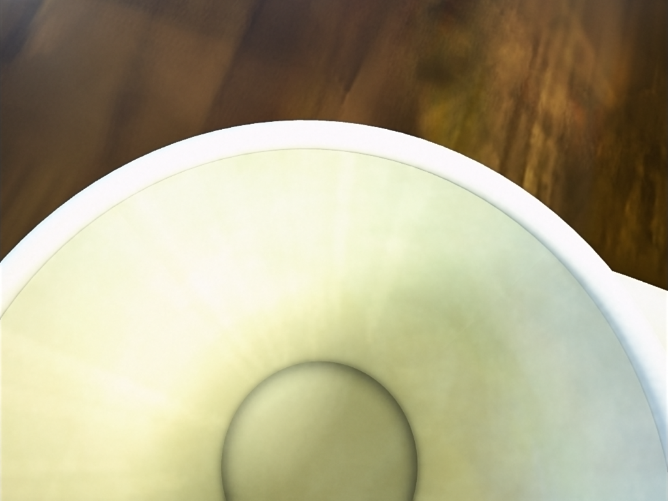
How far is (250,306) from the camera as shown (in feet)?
0.39

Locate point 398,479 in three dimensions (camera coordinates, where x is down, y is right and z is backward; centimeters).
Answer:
(6.7, 1.9, -15.5)

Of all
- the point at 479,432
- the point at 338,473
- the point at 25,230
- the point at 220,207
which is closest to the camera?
the point at 220,207

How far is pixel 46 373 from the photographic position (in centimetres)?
7.5

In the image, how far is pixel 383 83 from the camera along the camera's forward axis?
21.6 centimetres

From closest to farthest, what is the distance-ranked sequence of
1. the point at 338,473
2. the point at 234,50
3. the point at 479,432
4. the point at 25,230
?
the point at 479,432
the point at 338,473
the point at 25,230
the point at 234,50

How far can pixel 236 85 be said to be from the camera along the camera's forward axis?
8.48 inches

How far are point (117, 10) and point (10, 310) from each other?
0.673 ft

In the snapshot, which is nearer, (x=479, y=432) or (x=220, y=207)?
(x=220, y=207)

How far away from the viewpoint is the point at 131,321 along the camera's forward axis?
3.53 inches

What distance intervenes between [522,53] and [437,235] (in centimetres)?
17.3

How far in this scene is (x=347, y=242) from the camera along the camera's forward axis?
96mm

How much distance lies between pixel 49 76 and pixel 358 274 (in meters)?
0.18

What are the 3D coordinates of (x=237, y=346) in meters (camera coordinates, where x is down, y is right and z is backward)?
(0.024, -0.024, -0.132)

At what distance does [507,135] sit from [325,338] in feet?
0.38

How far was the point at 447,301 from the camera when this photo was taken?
98 millimetres

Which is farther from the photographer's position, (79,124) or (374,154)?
(79,124)

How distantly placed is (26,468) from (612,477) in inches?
3.06

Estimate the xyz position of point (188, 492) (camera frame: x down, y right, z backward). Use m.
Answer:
(0.058, -0.035, -0.128)

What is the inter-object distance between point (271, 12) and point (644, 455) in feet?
0.72

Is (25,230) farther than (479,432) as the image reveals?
Yes

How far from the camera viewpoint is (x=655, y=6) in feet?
0.77

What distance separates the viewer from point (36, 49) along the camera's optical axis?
221mm
